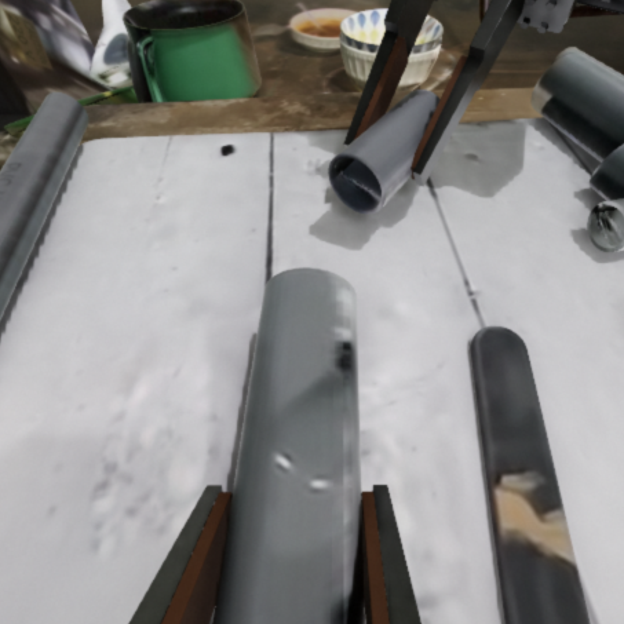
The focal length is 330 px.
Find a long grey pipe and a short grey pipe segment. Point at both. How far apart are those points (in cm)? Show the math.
Long grey pipe: at (6, 223), depth ≈ 14.2 cm
Short grey pipe segment: at (396, 146), depth ≈ 13.6 cm
Offset in the image plane ≈ 17.0 cm
Depth offset = 14.2 − 13.6 = 0.6 cm
Distance = √(offset in the image plane² + depth offset²) = √(17.0² + 0.6²) = 17.0 cm
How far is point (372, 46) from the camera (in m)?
0.523
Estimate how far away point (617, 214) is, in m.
0.160
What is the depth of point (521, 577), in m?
0.090
